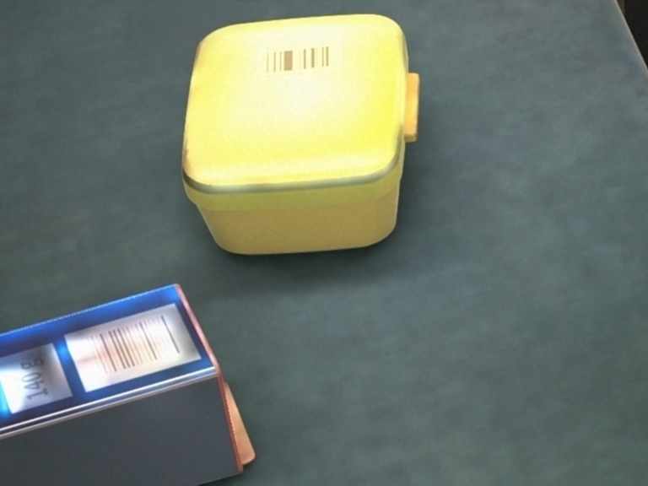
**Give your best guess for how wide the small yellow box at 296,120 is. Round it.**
8 centimeters

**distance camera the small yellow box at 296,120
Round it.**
97 centimeters

